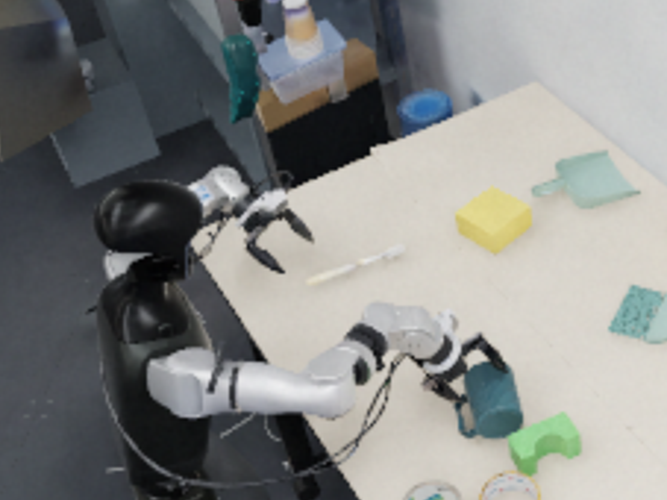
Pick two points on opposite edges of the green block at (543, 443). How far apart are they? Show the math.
Real span: about 10.9 cm
Opposite edges: (511, 458), (578, 429)
Span in the image = sqrt((578 - 511)^2 + (458 - 429)^2) = 73 px
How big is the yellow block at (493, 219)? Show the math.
Real span: about 11.6 cm
Opposite edges: (469, 238), (519, 200)
Span in the image = sqrt((519 - 469)^2 + (238 - 200)^2) = 63 px
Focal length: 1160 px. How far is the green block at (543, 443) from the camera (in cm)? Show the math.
Distance from the camera = focal length * real span / span in the image = 1160 * 10.9 / 73 = 173.2 cm
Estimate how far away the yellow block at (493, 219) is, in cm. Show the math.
Distance from the camera = focal length * real span / span in the image = 1160 * 11.6 / 63 = 213.6 cm
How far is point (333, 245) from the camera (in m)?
2.17
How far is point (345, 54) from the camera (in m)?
2.95
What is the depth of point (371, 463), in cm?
178.6
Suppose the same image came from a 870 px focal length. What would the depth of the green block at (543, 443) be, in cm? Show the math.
Distance from the camera = focal length * real span / span in the image = 870 * 10.9 / 73 = 129.9 cm
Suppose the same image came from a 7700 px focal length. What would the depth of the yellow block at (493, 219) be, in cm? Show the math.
Distance from the camera = focal length * real span / span in the image = 7700 * 11.6 / 63 = 1417.8 cm
